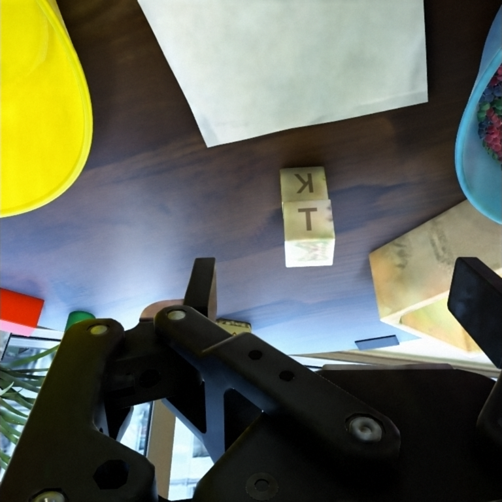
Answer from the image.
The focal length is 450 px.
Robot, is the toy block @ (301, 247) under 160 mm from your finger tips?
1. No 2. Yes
2. Yes
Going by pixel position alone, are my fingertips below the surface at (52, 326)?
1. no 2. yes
1. no
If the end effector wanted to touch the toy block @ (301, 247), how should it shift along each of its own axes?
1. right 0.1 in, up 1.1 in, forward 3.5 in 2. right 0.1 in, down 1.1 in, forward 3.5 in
2. right 0.1 in, down 1.1 in, forward 3.5 in
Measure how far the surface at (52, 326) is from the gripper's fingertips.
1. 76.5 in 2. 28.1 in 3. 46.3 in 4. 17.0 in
4. 17.0 in
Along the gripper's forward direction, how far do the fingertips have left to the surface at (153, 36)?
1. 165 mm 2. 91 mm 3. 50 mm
2. 91 mm
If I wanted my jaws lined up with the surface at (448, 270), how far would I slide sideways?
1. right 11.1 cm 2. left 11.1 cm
1. right 11.1 cm
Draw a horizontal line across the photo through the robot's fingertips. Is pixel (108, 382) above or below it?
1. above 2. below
2. below
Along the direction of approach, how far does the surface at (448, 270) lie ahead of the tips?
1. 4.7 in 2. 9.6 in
1. 4.7 in
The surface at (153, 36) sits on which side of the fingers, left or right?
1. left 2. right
1. left
